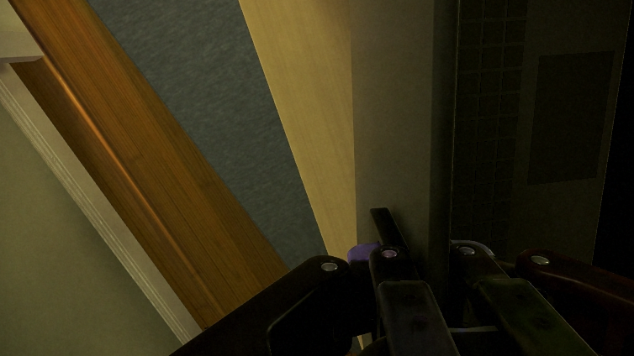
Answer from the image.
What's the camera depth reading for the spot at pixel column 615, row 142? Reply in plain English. Estimated at 39.2 cm.
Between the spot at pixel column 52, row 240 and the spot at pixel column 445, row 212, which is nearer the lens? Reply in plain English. Pretty sure it's the spot at pixel column 445, row 212.
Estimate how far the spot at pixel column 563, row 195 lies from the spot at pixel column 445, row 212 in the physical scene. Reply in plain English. Somewhere around 33.7 cm.
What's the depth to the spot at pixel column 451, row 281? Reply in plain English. Approximately 12.4 cm.
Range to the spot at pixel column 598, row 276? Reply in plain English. It's roughly 10.8 cm from the lens.
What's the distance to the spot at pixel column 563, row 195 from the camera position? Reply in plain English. The depth is 38.4 cm.
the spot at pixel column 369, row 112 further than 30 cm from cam no
